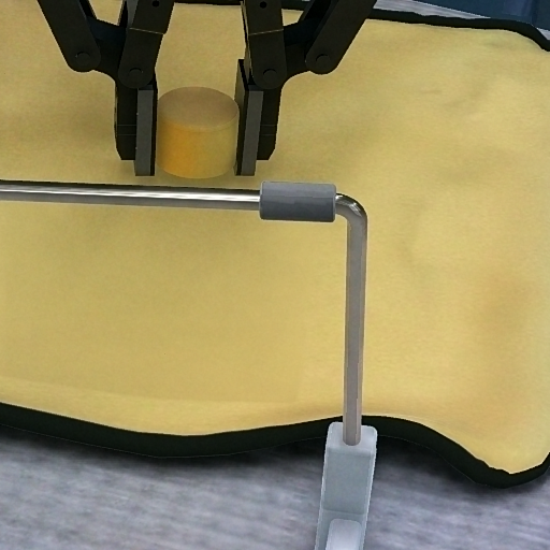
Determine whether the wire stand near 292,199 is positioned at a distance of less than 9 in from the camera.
nope
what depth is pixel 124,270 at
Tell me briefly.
The z-distance from the camera to pixel 124,270 is 26.0 in.
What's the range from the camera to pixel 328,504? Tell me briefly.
The distance between the lens and pixel 328,504 is 21.7 in.
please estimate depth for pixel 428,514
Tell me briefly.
Along the camera's viewing axis, pixel 428,514 is 22.8 in out.
